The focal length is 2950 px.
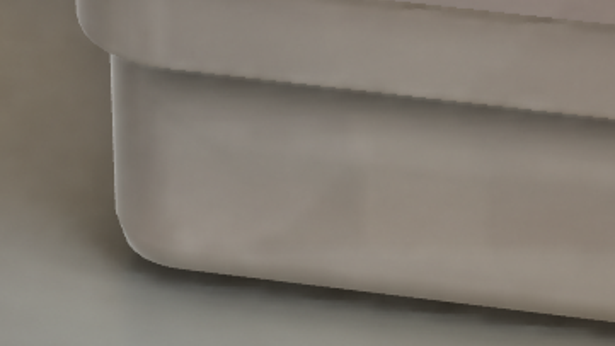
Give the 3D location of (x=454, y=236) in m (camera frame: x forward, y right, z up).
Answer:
(0.675, 0.034, -0.014)

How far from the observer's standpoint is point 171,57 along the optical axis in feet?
2.16

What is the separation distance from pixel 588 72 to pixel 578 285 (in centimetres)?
6.0

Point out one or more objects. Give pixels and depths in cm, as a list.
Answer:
- box (557, 159): 66.0 cm

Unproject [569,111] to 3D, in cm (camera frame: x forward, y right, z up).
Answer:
(64.5, 5.7, 1.3)

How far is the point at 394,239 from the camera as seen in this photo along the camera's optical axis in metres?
0.68

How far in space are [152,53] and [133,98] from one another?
22 mm

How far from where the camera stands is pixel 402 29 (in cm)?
64.4

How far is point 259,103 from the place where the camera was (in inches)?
26.33

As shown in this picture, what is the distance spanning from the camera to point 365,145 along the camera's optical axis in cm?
66.9

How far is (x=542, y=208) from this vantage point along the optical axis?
667 millimetres

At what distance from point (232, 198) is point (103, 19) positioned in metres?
0.05

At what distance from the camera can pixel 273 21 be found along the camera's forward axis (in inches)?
25.57

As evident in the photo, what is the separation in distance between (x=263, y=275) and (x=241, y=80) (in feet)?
0.17

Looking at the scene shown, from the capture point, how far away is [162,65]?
26.02 inches
